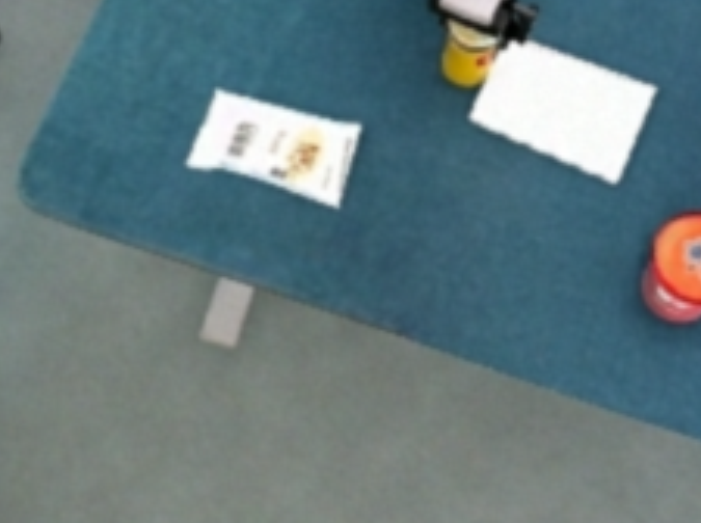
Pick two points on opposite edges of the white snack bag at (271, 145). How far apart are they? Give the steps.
Physical size ≈ 20.4 cm
Opposite edges: (202, 126), (348, 166)
Apparent size = √((348 − 202)² + (166 − 126)²) = 151 px
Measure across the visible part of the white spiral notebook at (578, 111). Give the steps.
Physical size ≈ 20.8 cm
Opposite edges: (489, 73), (635, 135)
Apparent size = √((635 − 489)² + (135 − 73)²) = 159 px
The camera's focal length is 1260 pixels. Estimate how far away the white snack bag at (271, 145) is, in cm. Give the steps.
Distance = focal length × physical size ÷ apparent size = 1260 × 20.4 ÷ 151 = 170.2 cm
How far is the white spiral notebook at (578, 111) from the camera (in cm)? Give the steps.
Distance = focal length × physical size ÷ apparent size = 1260 × 20.8 ÷ 159 = 164.8 cm
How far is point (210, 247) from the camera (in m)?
1.64
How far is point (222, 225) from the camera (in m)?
1.65
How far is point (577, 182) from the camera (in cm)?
164.8
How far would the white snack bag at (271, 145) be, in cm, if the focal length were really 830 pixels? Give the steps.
Distance = focal length × physical size ÷ apparent size = 830 × 20.4 ÷ 151 = 112.1 cm
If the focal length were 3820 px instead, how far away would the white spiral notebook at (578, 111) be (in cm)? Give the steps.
Distance = focal length × physical size ÷ apparent size = 3820 × 20.8 ÷ 159 = 499.7 cm
